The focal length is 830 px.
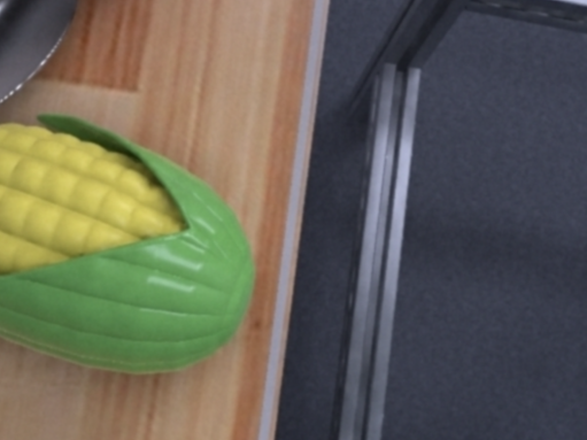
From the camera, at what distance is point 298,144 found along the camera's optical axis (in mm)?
190

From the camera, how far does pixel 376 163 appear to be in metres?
0.833

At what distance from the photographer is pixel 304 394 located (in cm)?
91.5

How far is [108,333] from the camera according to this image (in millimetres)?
139

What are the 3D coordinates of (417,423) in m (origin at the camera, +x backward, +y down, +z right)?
(-0.929, 0.228, 0.138)

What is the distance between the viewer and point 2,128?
153mm

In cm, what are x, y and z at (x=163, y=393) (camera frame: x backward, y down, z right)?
(-16.9, 3.6, -2.7)

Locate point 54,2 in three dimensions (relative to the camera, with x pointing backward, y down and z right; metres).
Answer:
(-0.181, -0.047, -0.052)

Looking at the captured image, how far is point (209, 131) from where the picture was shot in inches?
7.36

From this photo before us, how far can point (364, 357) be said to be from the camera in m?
0.787

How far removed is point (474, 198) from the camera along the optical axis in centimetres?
102.0

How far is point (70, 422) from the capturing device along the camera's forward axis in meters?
0.163

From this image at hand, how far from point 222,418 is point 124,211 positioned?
5.4 cm
